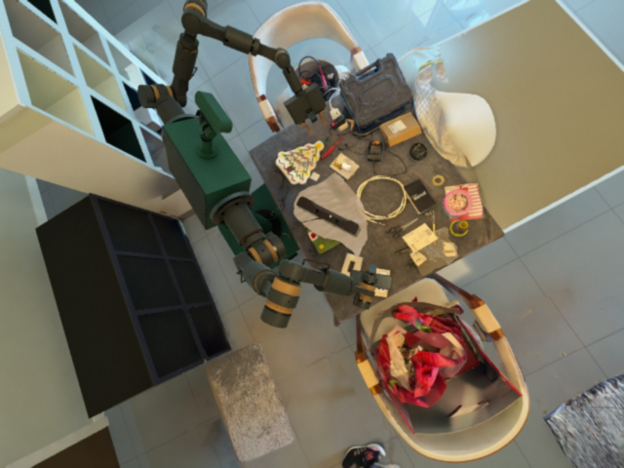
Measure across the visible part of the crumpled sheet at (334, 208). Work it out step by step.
True size: about 33.5 cm
Endpoints: (303, 190), (366, 227)
Size in pixels = sqrt((366 - 303)^2 + (227 - 190)^2) = 73 px
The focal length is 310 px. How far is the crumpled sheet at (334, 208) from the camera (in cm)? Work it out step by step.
Distance = focal length * true size / size in pixels = 310 * 33.5 / 73 = 142.3 cm
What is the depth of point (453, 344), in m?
1.19
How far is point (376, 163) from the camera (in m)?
1.39
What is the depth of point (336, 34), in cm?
162.1
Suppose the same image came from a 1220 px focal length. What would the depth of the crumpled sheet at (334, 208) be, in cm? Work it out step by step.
Distance = focal length * true size / size in pixels = 1220 * 33.5 / 73 = 559.9 cm
